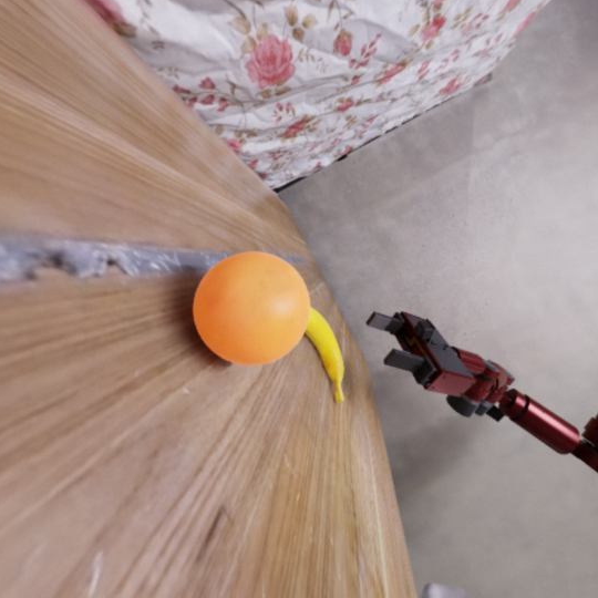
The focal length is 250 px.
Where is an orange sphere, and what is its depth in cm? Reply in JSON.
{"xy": [250, 303], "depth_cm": 13.9}
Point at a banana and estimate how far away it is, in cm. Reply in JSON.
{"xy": [319, 338], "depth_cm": 38.8}
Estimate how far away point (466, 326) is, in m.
0.992
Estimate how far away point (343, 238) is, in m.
1.008
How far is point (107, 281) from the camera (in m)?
0.122
